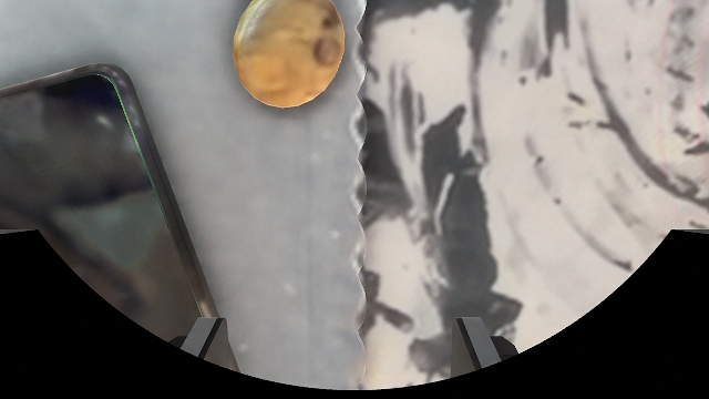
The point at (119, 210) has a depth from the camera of 23.8 cm.
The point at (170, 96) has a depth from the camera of 24.0 cm.
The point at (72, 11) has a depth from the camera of 23.2 cm.
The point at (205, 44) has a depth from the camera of 23.6 cm.
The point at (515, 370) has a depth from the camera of 1.7 cm.
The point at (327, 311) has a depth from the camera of 26.0 cm.
